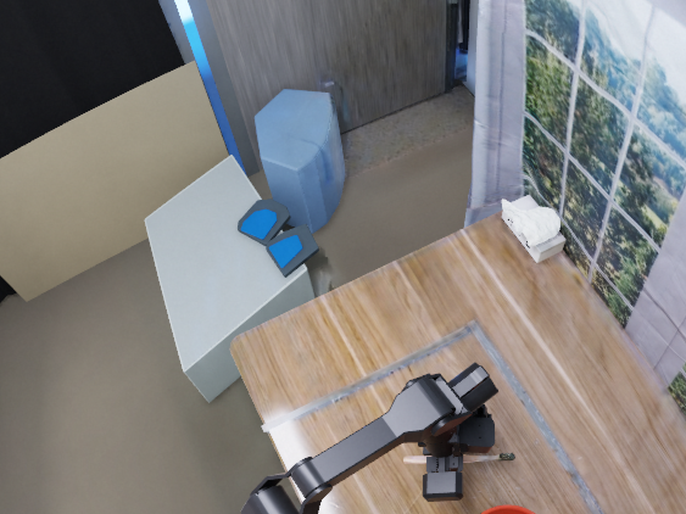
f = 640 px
[request] What distance is the crumpled tissue at (536, 224) from the camera at?
A: 3.3 meters
B: 0.8 meters
C: 2.1 meters
D: 1.3 meters
[reply] D
[request] Give an estimate of the distance between the white rectangular box at (221, 246) and the blue bin at (304, 188).
A: 0.7 meters
B: 0.4 meters
[reply] B
[request] dist pixel (535, 49) to the crumpled tissue at (536, 224)?
A: 0.4 meters
B: 0.2 meters
C: 0.1 meters
[reply] A
[request] In this picture, how far from the camera is the white rectangular box at (221, 246)?
A: 2.2 meters
B: 1.0 meters
[reply] A
